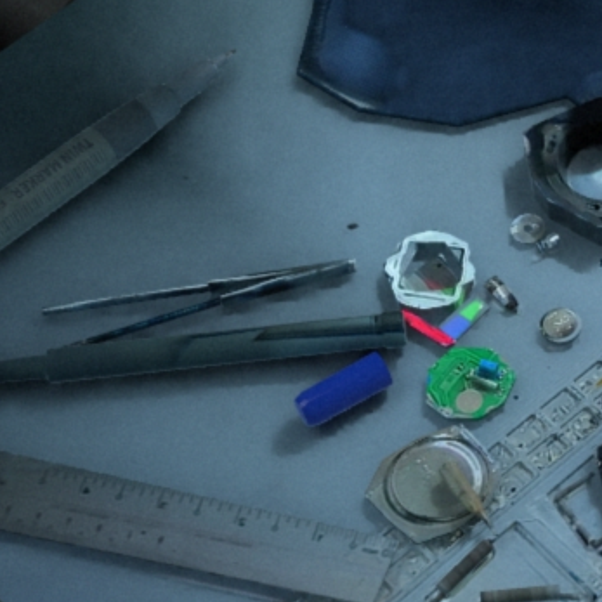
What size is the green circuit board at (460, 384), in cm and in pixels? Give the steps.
True span ≈ 2.6 cm
Endpoints: (427, 384), (513, 384)
Apparent span = 513 - 427 = 86 px
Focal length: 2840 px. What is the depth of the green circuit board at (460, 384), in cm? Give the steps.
Depth = focal length * true span / apparent span = 2840 * 2.6 / 86 = 85.9 cm
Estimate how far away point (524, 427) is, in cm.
84.0
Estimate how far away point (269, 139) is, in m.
0.906
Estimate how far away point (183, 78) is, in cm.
90.6
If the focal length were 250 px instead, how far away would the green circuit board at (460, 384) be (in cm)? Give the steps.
Depth = focal length * true span / apparent span = 250 * 2.6 / 86 = 7.6 cm
